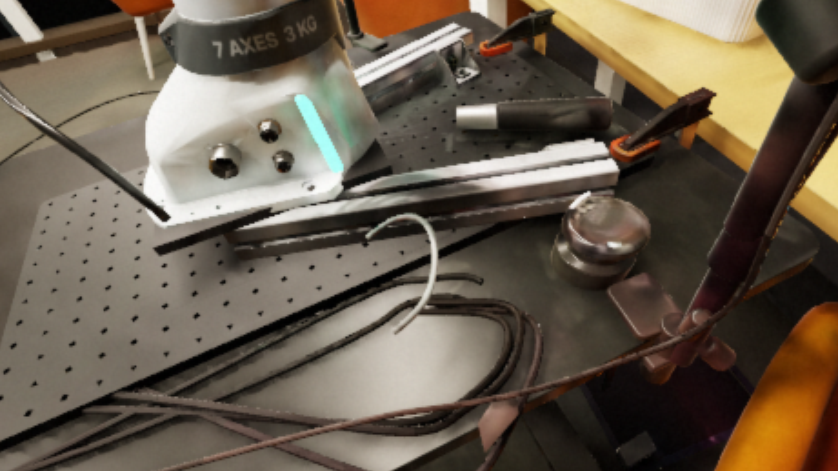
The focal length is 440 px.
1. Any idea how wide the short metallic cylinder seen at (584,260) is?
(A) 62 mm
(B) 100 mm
(A) 62 mm
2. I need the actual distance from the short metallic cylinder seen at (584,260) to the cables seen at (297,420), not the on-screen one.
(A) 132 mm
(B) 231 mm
(B) 231 mm
